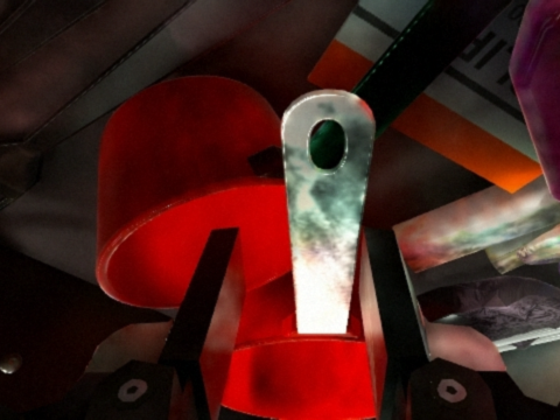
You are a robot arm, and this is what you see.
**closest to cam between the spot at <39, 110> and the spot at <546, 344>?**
The spot at <39, 110>

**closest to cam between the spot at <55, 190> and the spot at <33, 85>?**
The spot at <33, 85>

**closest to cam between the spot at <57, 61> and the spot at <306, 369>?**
The spot at <57, 61>

